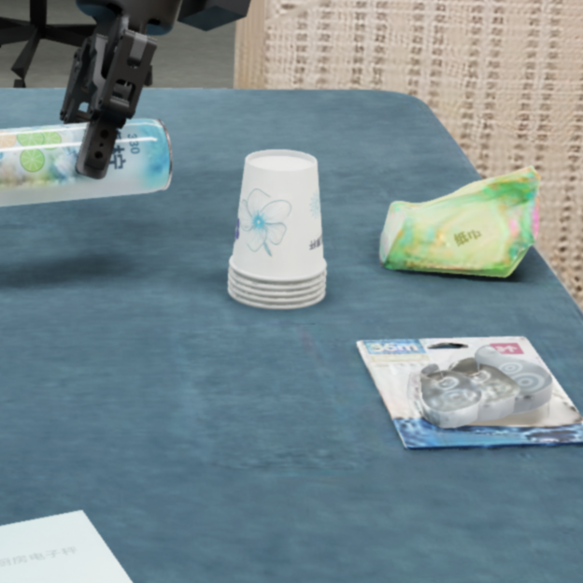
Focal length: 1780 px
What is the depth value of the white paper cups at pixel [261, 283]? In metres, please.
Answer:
Around 1.29 m.
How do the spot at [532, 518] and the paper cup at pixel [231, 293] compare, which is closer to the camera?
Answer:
The closer one is the spot at [532, 518].
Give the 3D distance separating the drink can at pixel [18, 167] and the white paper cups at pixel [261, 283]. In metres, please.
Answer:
It comes to 0.19 m.
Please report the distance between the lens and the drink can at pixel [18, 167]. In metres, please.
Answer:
1.26 m.
